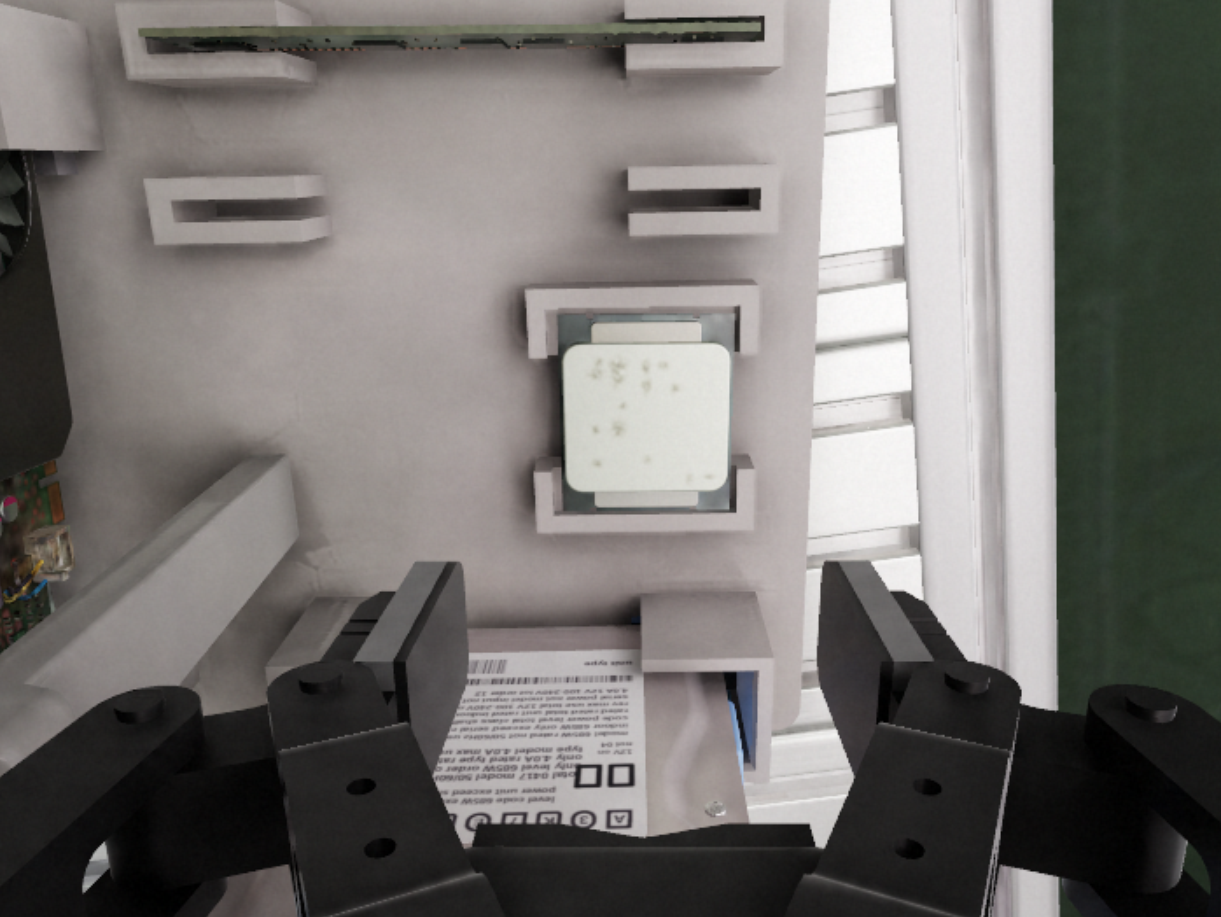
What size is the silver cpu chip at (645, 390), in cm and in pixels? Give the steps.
Real size ≈ 5.2 cm
Edges: (645, 313), (645, 511)
Size in the image = 511 − 313 = 198 px
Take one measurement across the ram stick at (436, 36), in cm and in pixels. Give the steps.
Real size ≈ 13.3 cm
Edges: (152, 40), (757, 33)
Size in the image = √((757 − 152)² + (40 − 33)²) = 605 px
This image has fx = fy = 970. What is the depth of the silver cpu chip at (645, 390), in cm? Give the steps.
Depth = focal length × real size ÷ size in the image = 970 × 5.2 ÷ 198 = 25.5 cm
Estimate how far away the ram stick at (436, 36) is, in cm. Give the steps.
Depth = focal length × real size ÷ size in the image = 970 × 13.3 ÷ 605 = 21.3 cm
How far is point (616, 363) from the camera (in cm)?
24.5
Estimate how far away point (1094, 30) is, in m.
1.00
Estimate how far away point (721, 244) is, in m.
0.25
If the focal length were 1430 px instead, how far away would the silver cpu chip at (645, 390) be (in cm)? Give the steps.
Depth = focal length × real size ÷ size in the image = 1430 × 5.2 ÷ 198 = 37.6 cm
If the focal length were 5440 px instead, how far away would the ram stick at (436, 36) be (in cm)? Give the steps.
Depth = focal length × real size ÷ size in the image = 5440 × 13.3 ÷ 605 = 119.6 cm
